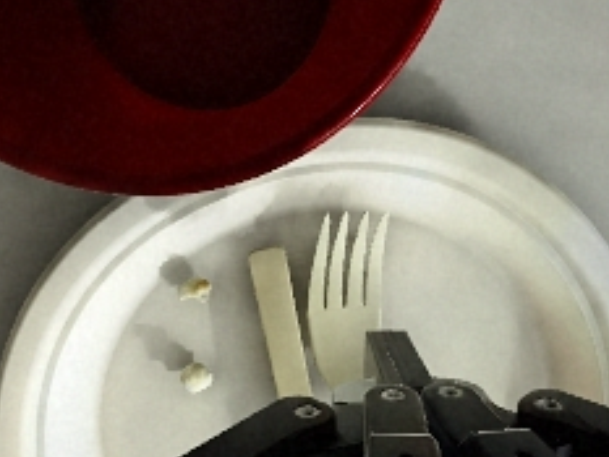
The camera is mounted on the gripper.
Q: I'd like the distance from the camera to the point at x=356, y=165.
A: Approximately 7 in.
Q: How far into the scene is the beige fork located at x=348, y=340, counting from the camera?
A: Roughly 8 in.
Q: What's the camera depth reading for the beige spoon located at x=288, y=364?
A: 8 in, roughly.
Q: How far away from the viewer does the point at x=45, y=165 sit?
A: It's about 3 in away.
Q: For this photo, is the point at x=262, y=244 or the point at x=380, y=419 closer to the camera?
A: the point at x=380, y=419
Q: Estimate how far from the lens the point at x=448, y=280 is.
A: Roughly 8 in from the viewpoint.
